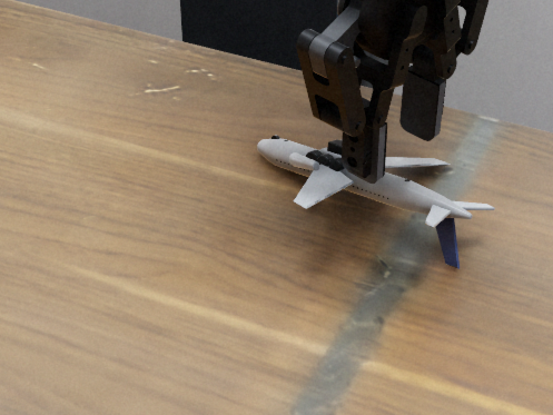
* **the toy airplane seen at column 393, row 186 distance from lens:** 774 millimetres
* **the spot at pixel column 108, row 5 distance from viewpoint:** 2022 millimetres
* **distance camera to the spot at pixel column 509, row 49:** 1799 millimetres
* **far object the spot at pixel column 349, row 373 vs the spot at pixel column 476, row 151:** the spot at pixel column 476, row 151
* **the spot at pixel column 389, row 50 z distance from camera:** 710 millimetres
* **distance from camera to the spot at pixel column 394, row 268:** 768 millimetres
* **the spot at pixel column 210, row 299 range from camera:** 751 millimetres
